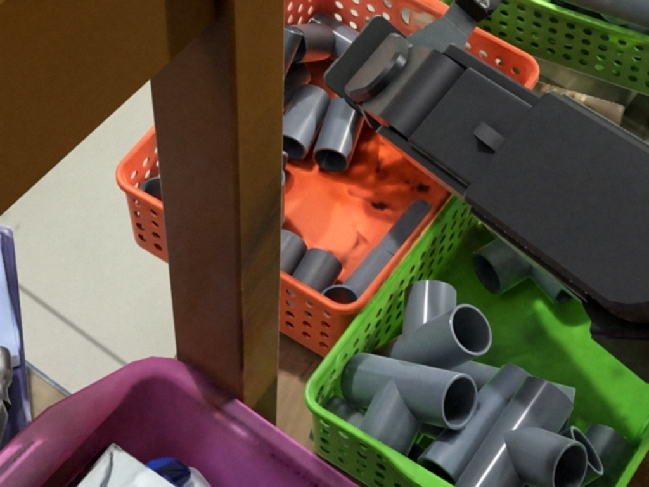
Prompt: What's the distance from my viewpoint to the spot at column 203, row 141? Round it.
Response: 0.63 meters

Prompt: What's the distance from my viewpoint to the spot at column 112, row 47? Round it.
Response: 0.51 meters

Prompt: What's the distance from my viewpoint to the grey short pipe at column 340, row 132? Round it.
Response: 1.19 meters

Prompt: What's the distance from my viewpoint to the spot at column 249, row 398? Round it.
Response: 0.82 meters

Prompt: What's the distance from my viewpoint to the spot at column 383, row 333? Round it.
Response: 1.10 meters

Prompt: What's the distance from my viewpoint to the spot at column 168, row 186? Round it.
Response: 0.68 meters

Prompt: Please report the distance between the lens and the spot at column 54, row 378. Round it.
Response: 1.35 meters

